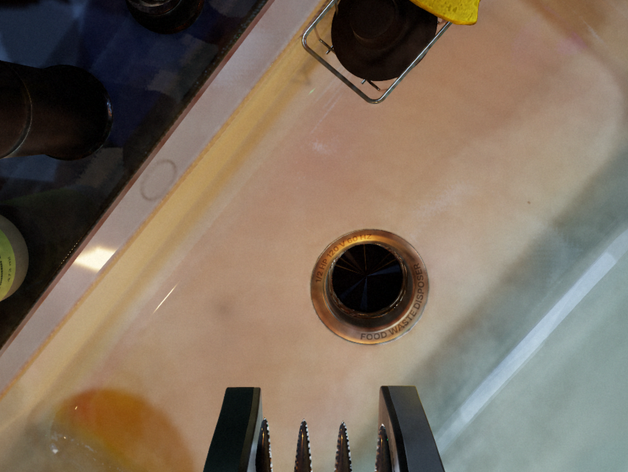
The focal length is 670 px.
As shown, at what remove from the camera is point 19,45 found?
404 mm

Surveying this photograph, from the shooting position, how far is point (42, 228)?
42.2 cm

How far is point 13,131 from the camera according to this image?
11.63 inches

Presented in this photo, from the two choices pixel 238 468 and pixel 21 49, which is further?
pixel 21 49

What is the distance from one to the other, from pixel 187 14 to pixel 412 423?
13.06 inches

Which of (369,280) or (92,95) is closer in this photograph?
(92,95)

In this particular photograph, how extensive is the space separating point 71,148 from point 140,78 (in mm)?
60

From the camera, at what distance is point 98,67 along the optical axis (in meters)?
0.405

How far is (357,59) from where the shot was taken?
20.10 inches

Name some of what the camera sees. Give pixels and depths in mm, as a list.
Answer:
- dark cylinder (73,118): 360 mm
- wire sponge holder (366,99): 476 mm
- sink drain (374,293): 710 mm

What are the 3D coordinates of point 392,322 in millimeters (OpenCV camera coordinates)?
(77, 86, 668)

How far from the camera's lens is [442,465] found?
0.101 metres

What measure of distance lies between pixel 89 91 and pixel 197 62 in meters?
0.065

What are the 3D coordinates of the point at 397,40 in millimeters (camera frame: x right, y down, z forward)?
(61, -143, 494)

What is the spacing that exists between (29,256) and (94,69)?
4.90 inches

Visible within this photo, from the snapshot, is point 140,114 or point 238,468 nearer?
point 238,468

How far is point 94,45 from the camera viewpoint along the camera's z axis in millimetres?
404

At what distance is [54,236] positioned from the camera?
0.423m
